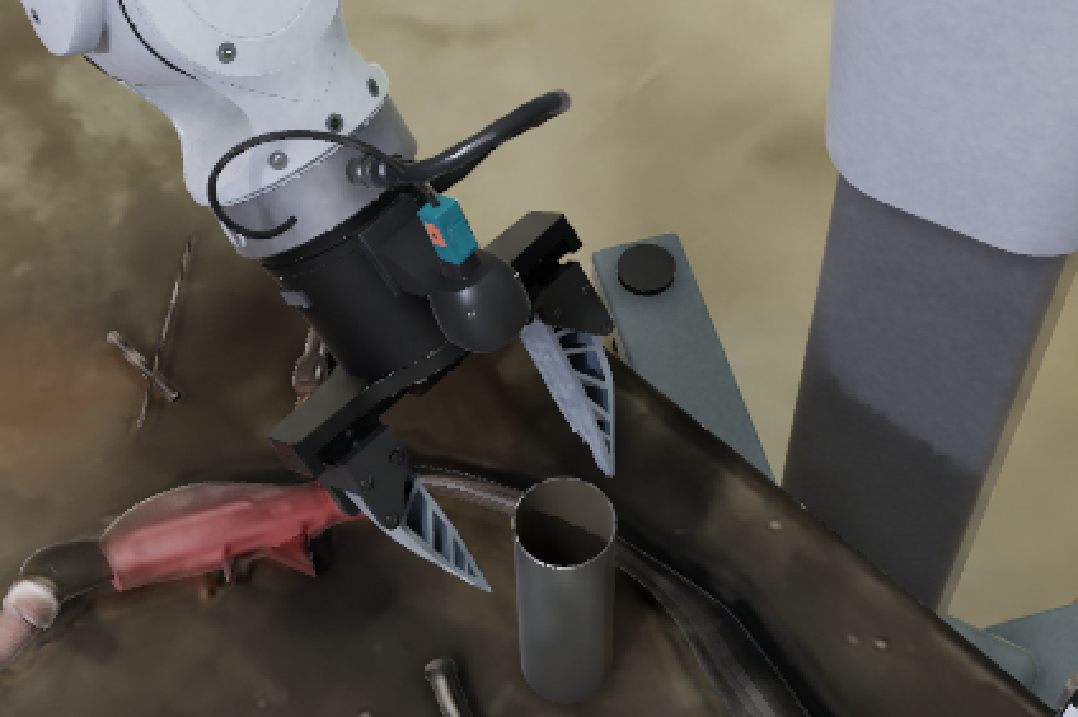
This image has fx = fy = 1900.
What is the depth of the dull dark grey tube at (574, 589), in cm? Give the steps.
Physical size ≈ 4.0 cm
Opposite edges: (516, 589), (614, 589)
Size in the image = 614 - 516 = 98 px
Distance from the camera = focal length · physical size / size in the image = 1900 · 4.0 / 98 = 77.6 cm
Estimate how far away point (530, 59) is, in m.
2.179
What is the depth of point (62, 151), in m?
1.037
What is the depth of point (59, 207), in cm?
101.6
